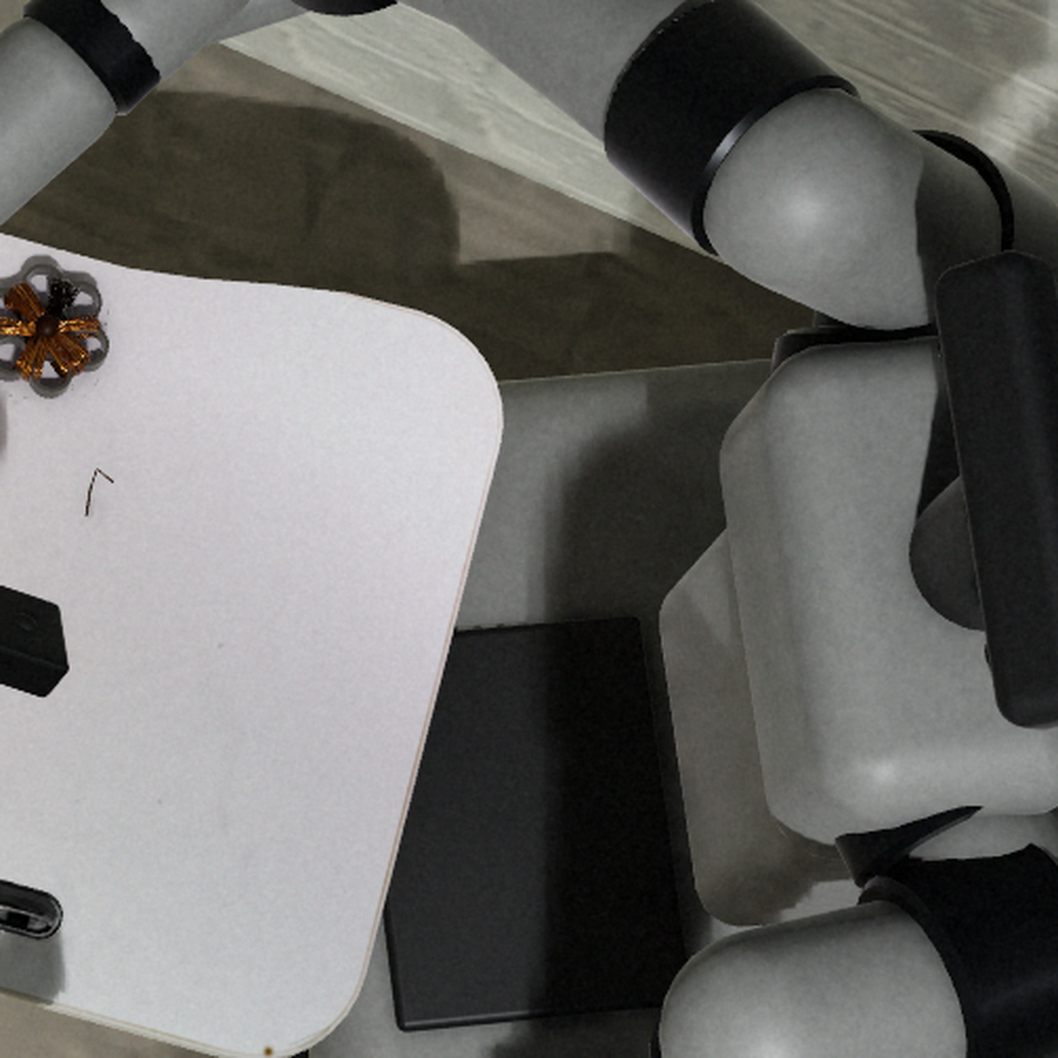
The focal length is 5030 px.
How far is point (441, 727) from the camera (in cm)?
253.4
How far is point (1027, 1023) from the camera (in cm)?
198.0
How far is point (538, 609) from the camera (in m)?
2.560
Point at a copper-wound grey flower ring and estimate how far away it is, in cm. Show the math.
Position in the image: (45, 322)
Edges: (14, 284), (73, 375)
Span in pixels = √((73 − 14)² + (375 − 284)²) = 108 px
True span ≈ 5.4 cm
Distance from the camera = focal length × true span / span in pixels = 5030 × 5.4 / 108 = 251.5 cm
